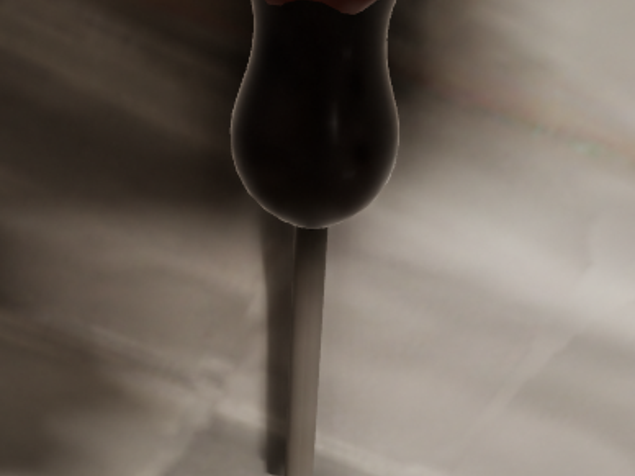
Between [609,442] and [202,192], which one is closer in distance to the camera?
[202,192]

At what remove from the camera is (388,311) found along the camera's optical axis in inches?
8.90

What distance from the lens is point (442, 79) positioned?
19.5cm

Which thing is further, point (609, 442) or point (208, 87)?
point (609, 442)

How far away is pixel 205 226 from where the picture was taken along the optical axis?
216 mm

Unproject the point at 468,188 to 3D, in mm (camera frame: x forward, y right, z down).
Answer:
(208, 30, -10)

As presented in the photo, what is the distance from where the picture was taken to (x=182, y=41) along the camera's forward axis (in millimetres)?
193

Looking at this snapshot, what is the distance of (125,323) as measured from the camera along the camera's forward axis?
0.757ft

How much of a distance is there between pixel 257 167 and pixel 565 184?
6.6 centimetres

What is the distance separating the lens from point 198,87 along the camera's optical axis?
198 mm

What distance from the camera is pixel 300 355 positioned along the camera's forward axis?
20.9 cm

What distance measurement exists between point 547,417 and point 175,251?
9.2 centimetres

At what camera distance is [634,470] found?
9.82 inches

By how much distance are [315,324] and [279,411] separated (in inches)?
1.78

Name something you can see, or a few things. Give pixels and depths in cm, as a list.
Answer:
- reddish-brown handled screwdriver (313, 28): 16.1 cm

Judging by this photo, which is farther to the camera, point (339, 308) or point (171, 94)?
point (339, 308)

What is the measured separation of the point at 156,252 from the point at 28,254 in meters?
0.026

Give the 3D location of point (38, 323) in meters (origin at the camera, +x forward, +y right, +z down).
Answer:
(0.232, -0.059, 0.018)
